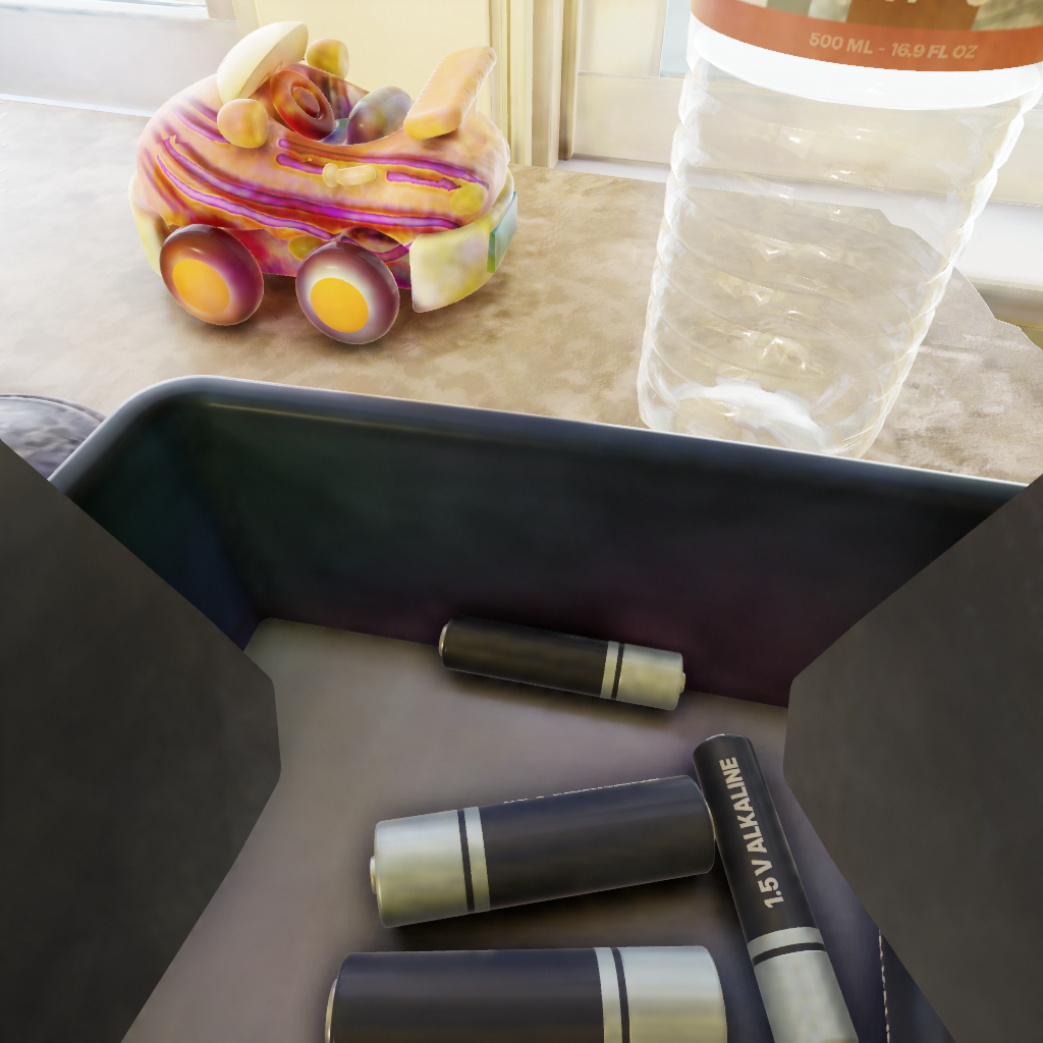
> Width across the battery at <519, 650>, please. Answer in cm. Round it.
1 cm
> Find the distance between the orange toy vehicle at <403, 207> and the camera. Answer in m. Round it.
0.21 m
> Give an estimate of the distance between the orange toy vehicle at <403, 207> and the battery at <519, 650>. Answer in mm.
138 mm
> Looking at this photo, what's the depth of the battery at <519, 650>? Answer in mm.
133 mm
